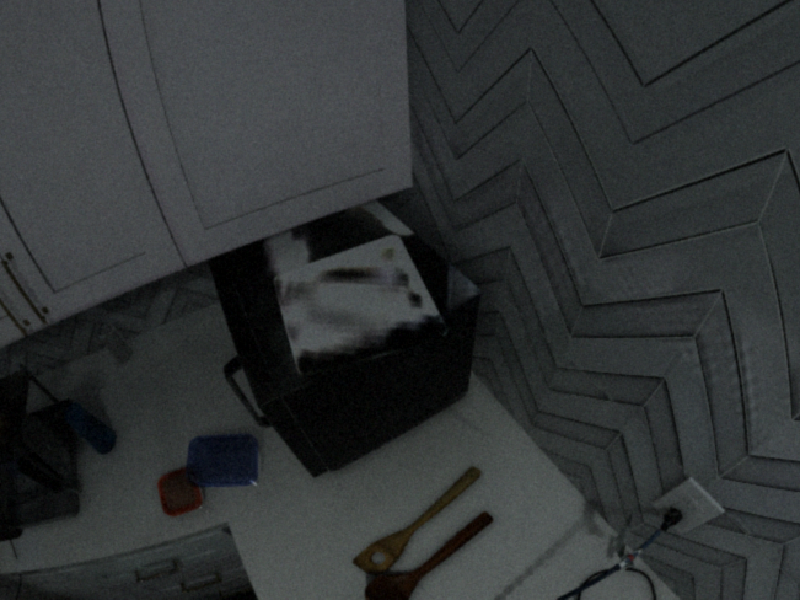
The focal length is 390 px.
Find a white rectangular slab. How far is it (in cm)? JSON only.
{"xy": [345, 289], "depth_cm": 58.4}
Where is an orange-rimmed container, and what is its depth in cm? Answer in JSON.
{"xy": [176, 491], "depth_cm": 58.5}
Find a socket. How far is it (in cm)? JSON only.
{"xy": [694, 508], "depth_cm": 35.6}
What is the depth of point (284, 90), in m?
0.569
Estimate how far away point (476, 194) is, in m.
0.621
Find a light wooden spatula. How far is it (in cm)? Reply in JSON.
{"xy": [393, 548], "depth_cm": 55.6}
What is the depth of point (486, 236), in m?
0.638
